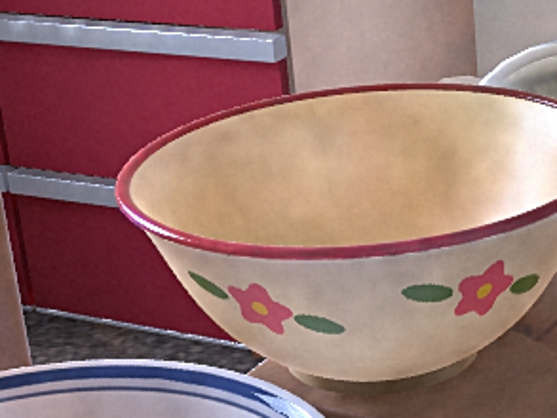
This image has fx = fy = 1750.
Q1. Tell me which of the bowl at (434, 240) and the surface at (257, 225) sits nearer to the lens.
A1. the bowl at (434, 240)

Q2. Estimate the distance from the camera to the surface at (168, 92).
A2. 246.3 centimeters

Q3. I want to know how far the surface at (19, 413) is from the camera.
A3. 63.7 centimeters

Q4. which one closer to camera, the surface at (185, 59) or the surface at (533, 327)?
A4. the surface at (533, 327)

